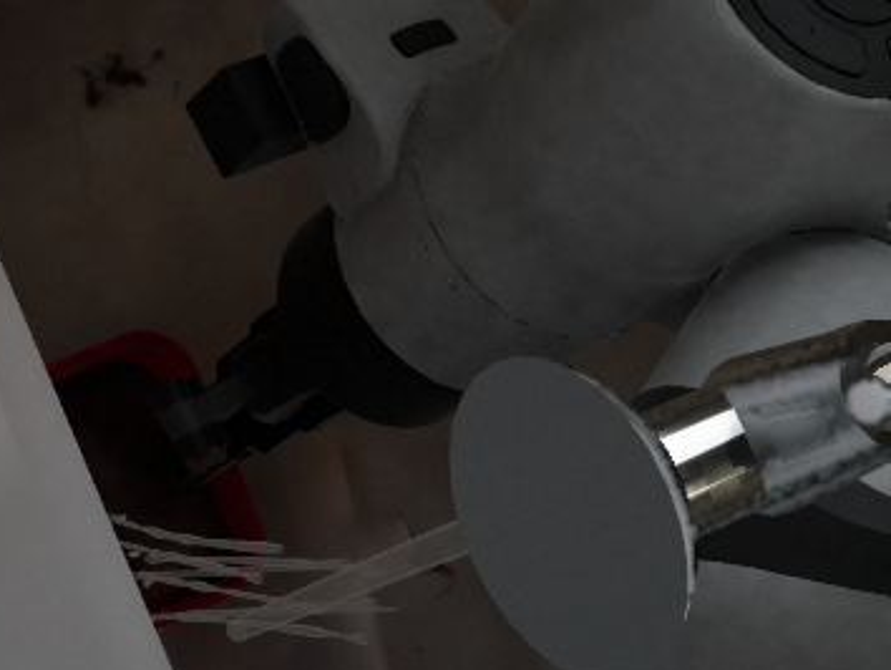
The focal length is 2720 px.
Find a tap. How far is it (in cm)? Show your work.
Location: (565, 520)
Edges: (461, 531), (825, 494)
Span in the image = √((825 - 461)² + (531 - 494)²) = 366 px
Actual span ≈ 5.6 cm
Depth = focal length · actual span / span in the image = 2720 · 5.6 / 366 = 41.6 cm
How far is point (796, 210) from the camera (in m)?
0.687
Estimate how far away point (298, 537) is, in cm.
99.7
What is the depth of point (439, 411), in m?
0.816
